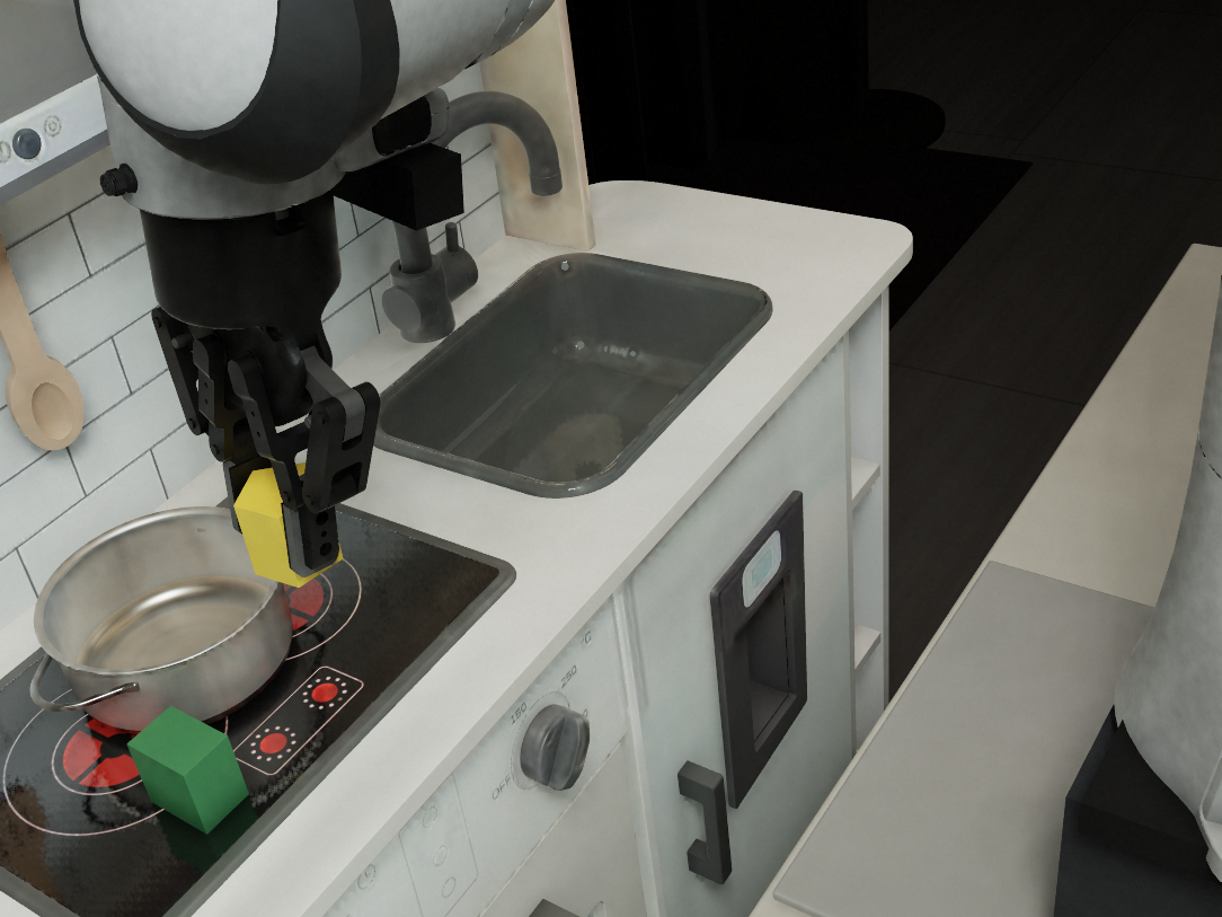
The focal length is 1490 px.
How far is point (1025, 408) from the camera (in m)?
1.738
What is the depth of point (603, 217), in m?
1.077
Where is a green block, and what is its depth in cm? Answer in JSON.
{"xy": [173, 758], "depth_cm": 64.0}
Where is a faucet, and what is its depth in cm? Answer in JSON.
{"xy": [445, 281], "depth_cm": 96.4}
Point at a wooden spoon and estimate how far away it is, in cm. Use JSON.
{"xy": [51, 412], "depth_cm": 76.5}
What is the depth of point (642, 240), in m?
1.039
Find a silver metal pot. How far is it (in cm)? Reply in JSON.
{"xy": [162, 581], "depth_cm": 78.3}
